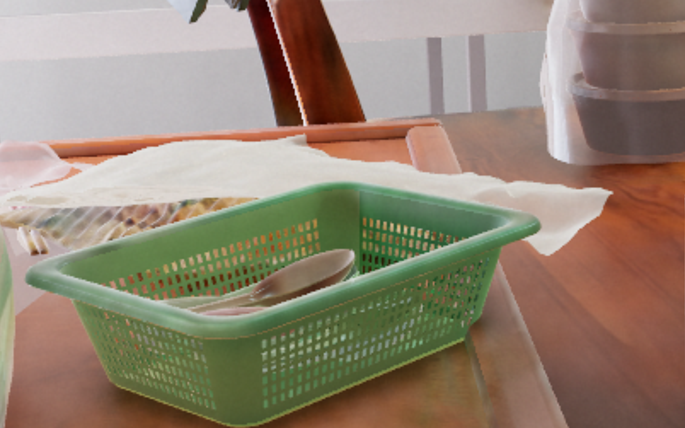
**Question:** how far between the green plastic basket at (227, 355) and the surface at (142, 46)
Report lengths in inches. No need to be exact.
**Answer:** 79 inches

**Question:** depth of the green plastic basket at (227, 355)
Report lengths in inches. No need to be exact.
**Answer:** About 25 inches.

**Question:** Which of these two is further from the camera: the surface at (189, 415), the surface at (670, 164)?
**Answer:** The surface at (670, 164) is more distant.

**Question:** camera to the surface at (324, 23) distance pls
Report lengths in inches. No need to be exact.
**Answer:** 47 inches.

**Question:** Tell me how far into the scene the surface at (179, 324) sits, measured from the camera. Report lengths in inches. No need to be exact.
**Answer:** I'd estimate 24 inches.

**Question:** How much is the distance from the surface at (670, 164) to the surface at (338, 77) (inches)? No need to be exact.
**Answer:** About 15 inches, straight-line.

